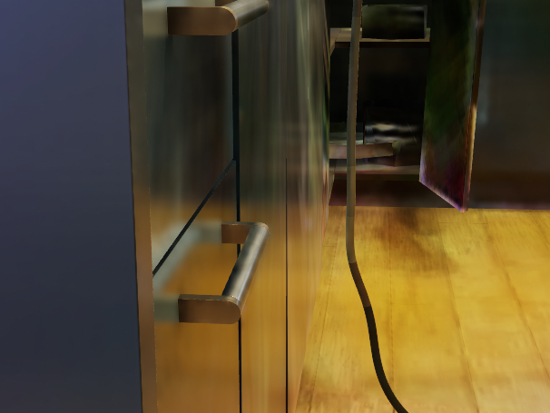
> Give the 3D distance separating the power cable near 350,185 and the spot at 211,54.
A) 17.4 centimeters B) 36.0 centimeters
B)
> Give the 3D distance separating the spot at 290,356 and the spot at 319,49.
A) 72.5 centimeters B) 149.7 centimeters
A)
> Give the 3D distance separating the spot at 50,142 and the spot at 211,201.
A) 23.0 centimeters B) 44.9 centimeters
A)
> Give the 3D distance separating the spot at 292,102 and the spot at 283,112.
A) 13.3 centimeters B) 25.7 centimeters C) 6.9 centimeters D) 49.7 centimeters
A)
